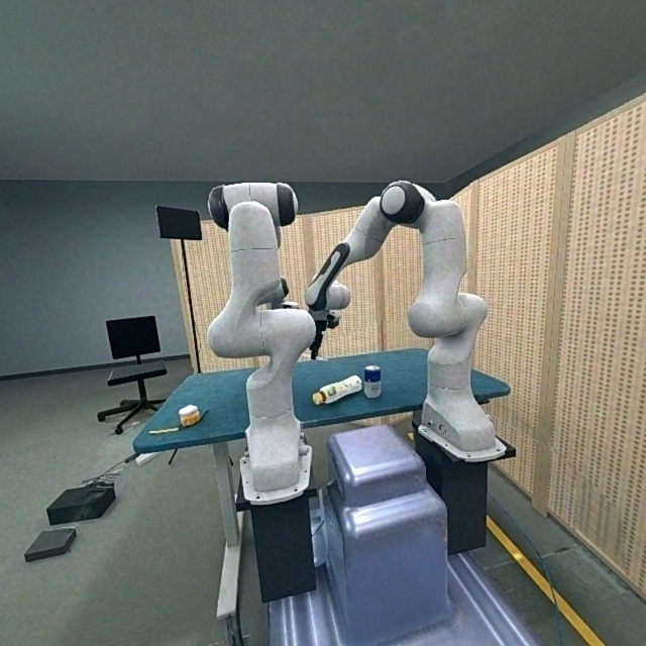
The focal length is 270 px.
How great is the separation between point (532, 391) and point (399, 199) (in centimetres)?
123.5

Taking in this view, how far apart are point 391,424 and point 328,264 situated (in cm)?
171.1

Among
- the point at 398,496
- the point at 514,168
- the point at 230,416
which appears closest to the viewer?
the point at 398,496

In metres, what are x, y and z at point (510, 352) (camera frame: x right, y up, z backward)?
(0.990, -0.157, -1.439)

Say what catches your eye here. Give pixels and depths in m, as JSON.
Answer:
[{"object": "light stand", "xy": [178, 228], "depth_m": 1.746}, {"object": "dark grey box", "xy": [52, 541], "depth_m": 1.335}, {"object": "blue white can", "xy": [372, 389], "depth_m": 1.042}, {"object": "white bottle", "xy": [349, 386], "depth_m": 1.078}, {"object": "black box", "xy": [97, 503], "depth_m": 1.501}]

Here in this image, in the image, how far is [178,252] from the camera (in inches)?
81.81

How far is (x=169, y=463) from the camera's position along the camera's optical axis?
193.4 cm

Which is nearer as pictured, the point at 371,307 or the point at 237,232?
the point at 237,232

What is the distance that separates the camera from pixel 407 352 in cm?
164.3

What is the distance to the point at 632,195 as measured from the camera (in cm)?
90.2

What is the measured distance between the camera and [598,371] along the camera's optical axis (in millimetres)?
1046

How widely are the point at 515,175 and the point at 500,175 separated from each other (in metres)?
0.096

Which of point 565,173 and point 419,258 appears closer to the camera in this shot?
point 565,173

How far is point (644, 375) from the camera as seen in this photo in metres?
0.910

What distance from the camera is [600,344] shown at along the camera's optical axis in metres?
1.032

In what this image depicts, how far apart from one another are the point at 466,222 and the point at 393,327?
83.9 cm

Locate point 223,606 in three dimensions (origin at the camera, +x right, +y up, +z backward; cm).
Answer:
(-37.5, -106.7, -102.5)

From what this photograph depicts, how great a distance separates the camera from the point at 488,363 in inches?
62.79
